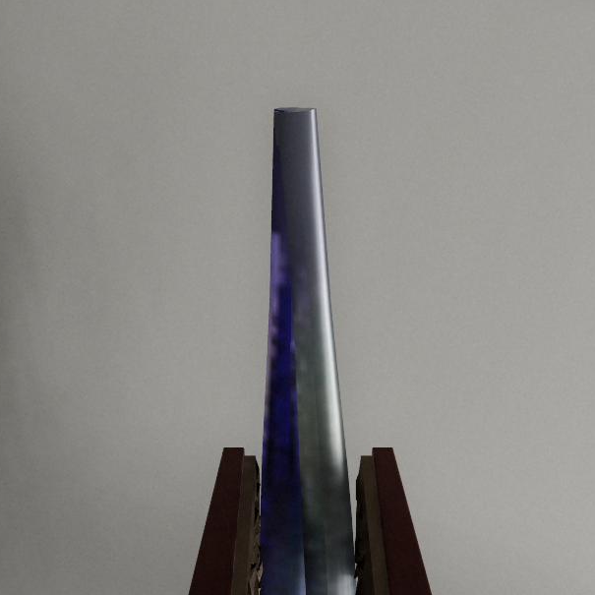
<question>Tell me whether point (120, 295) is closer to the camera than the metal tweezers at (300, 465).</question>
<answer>no</answer>
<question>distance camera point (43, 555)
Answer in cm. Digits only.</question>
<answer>24.7</answer>
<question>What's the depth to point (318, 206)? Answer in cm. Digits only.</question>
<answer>15.5</answer>
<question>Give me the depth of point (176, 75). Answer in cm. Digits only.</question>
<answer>20.2</answer>
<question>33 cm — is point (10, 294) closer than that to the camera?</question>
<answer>yes</answer>
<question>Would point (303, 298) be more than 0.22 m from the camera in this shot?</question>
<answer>no</answer>
